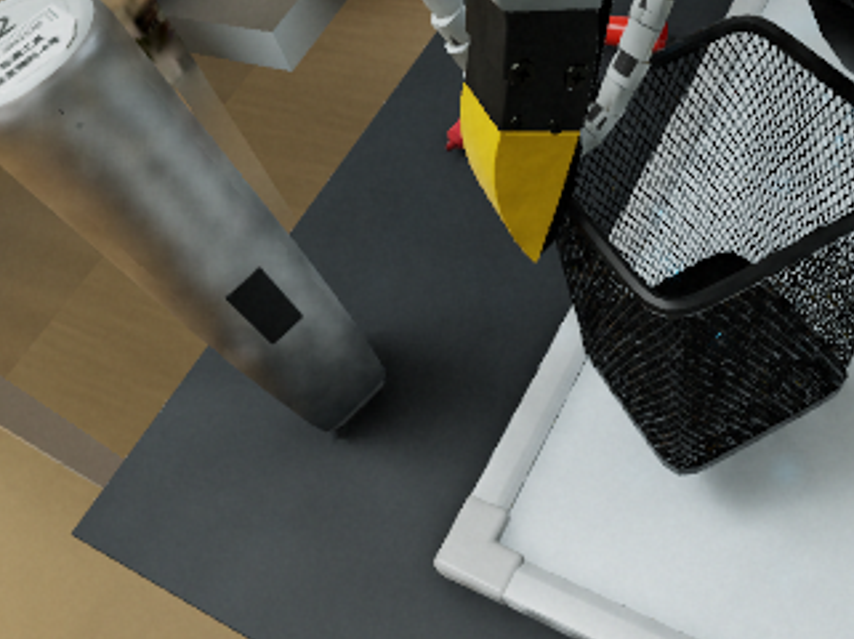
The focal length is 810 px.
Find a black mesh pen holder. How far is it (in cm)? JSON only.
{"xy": [623, 328], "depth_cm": 22.8}
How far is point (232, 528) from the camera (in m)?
0.358
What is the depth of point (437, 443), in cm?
35.9
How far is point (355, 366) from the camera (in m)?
0.345
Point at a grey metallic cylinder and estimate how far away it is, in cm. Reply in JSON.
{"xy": [59, 102], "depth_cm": 20.3}
